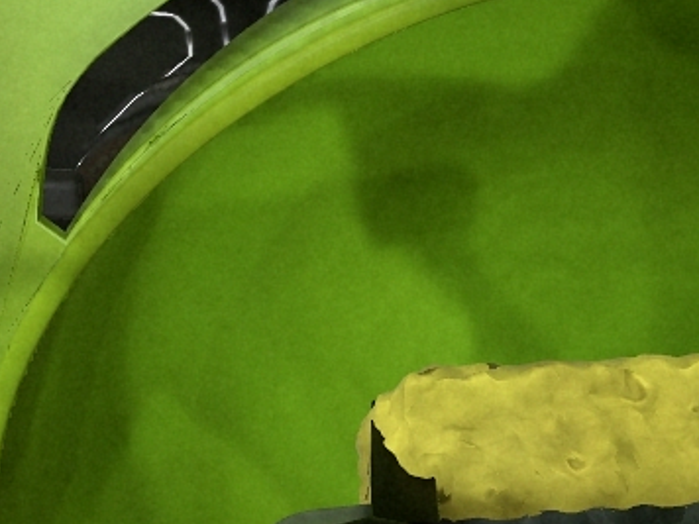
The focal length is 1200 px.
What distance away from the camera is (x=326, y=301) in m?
0.243

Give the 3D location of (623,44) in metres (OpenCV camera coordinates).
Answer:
(0.048, -0.038, 0.209)

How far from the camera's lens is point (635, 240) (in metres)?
0.240

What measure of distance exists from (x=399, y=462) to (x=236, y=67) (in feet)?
0.165

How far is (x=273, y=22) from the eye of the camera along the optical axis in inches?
5.96

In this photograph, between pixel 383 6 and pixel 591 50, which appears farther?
pixel 591 50

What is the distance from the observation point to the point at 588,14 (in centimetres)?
20.2

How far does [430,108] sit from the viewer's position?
0.220 metres

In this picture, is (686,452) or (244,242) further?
(244,242)

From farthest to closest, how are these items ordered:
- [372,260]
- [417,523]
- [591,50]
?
[372,260], [591,50], [417,523]

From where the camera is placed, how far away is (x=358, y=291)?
24.4 cm

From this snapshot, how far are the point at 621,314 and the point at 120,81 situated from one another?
0.445ft

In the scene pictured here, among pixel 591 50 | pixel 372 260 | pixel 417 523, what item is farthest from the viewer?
pixel 372 260

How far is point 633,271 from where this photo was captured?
0.799 feet

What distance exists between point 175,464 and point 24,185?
100mm

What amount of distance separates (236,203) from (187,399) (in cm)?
4.2

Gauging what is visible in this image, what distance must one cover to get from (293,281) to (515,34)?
0.218 feet

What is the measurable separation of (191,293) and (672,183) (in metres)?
0.095

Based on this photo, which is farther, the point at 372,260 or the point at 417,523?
the point at 372,260

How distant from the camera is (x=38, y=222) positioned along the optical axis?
0.487 feet

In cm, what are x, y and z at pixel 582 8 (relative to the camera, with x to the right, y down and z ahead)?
(3.9, -4.3, 20.1)

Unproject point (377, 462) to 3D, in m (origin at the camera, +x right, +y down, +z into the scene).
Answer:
(0.003, 0.024, 0.143)

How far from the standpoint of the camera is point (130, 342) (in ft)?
0.710
